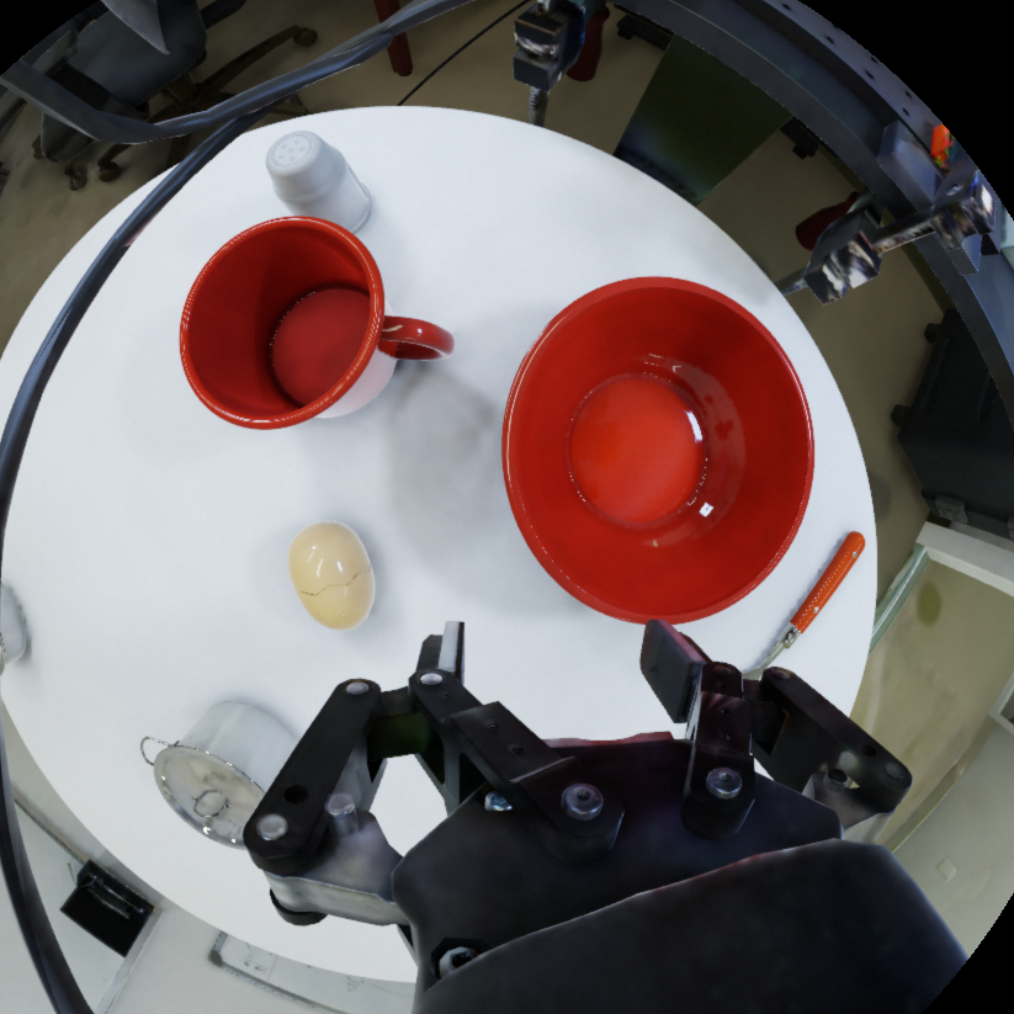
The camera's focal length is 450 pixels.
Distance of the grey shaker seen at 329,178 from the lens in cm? 15.4cm
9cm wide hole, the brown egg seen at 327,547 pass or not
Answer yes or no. yes
